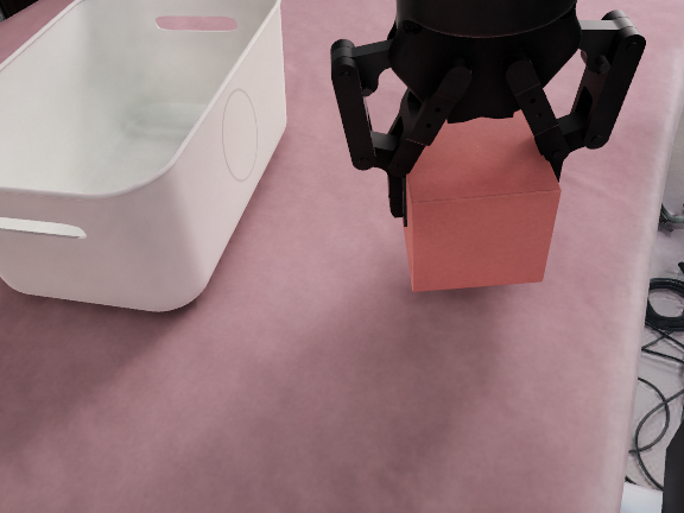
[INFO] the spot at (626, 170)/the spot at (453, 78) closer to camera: spot at (453, 78)
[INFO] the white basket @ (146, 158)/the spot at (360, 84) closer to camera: spot at (360, 84)
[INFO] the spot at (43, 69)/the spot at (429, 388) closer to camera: spot at (429, 388)
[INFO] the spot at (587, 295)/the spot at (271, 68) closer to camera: spot at (587, 295)
